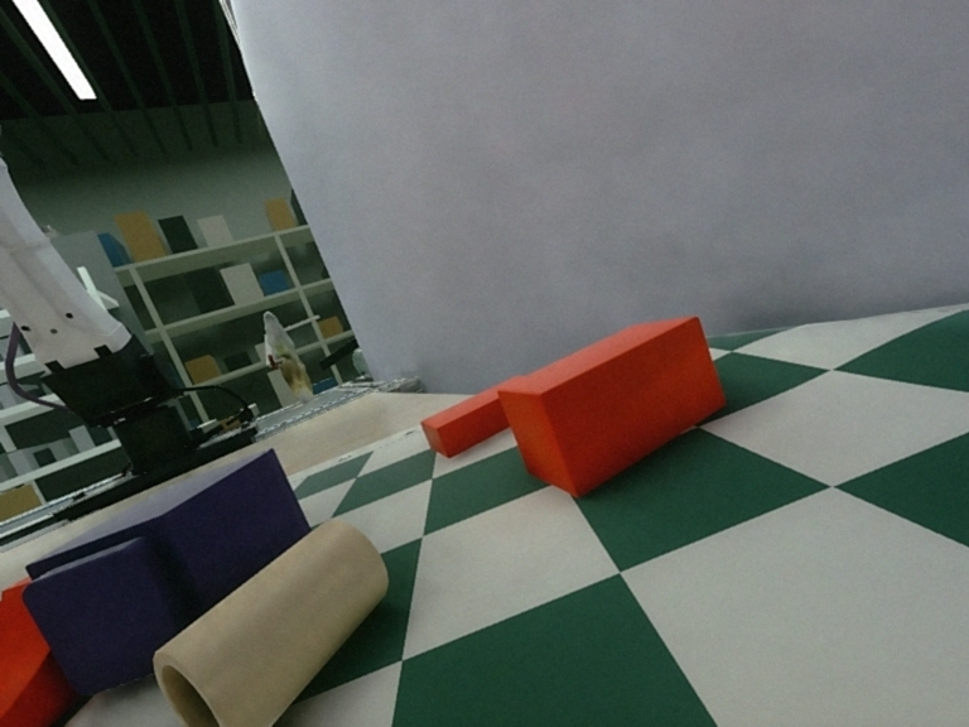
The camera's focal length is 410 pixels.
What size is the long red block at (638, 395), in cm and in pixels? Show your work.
Real size: about 5.6 cm
Endpoints: (520, 451), (712, 360)
Size in the image = sqrt((712 - 520)^2 + (451 - 360)^2) = 212 px
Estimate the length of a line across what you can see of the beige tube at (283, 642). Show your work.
Real size: about 1.8 cm
Endpoints: (240, 586), (311, 678)
Size in the image = sqrt((311 - 240)^2 + (678 - 586)^2) = 116 px
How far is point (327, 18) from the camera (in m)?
0.400
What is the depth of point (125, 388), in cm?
43.4
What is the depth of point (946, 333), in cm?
9.6
